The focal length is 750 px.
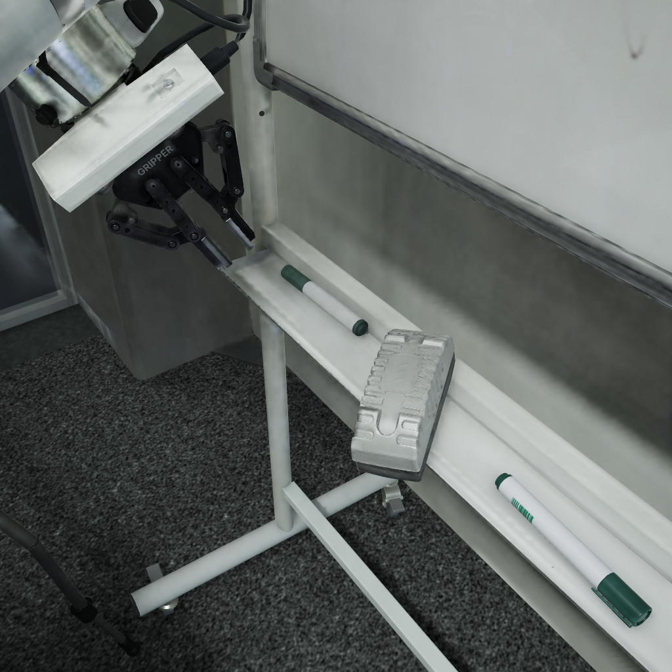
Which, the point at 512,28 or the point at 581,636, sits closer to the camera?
the point at 512,28

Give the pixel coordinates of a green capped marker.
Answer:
(525, 499)

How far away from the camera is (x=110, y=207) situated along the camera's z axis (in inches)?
56.17

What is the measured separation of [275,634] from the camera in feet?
3.986

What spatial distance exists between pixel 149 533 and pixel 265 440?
0.304 meters

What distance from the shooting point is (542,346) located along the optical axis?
0.999 meters

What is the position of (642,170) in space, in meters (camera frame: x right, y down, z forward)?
(0.174, -0.094, 0.424)

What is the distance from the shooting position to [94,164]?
1.594 feet

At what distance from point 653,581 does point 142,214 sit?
119.4 centimetres

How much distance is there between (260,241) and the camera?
899mm

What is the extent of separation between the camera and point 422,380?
604mm

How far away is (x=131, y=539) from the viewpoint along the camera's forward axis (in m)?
1.361

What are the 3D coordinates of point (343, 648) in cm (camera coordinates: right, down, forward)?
(1.2, 50.0, 119.6)

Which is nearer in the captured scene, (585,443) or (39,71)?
(39,71)

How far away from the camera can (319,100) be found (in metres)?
0.662

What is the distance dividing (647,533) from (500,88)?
0.331 metres

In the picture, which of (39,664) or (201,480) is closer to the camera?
(39,664)

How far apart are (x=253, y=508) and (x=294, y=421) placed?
0.240m
